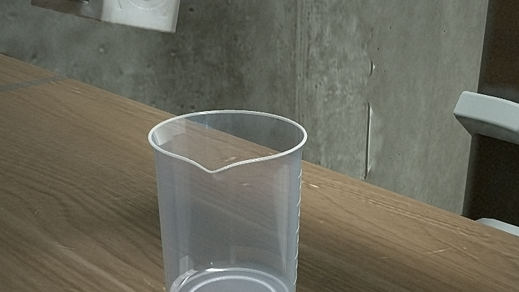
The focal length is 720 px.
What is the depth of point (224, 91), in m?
1.292
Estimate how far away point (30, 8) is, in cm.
98.0
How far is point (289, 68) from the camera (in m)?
1.401
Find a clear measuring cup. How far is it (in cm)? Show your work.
Pixel: (246, 261)
Edges: (159, 221), (299, 221)
Span in the image = 299 - 159 = 140 px
Physical span ~ 6.7 cm
Depth = focal length * physical span / span in the image = 720 * 6.7 / 140 = 34.5 cm
